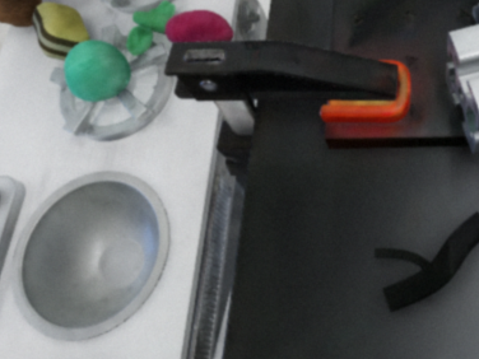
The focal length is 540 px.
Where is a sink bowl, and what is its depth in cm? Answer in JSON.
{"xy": [61, 267], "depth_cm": 57.3}
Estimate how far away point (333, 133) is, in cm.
24.4
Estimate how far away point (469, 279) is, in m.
0.217
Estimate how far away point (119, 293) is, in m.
0.568
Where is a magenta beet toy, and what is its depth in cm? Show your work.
Location: (162, 19)
Opposite edges: (130, 31), (221, 16)
Span in pixels = sqrt((221 - 130)**2 + (31 - 16)**2) = 92 px
Physical span ~ 10.5 cm
Distance from the camera = focal length * physical span / span in pixels = 540 * 10.5 / 92 = 61.6 cm
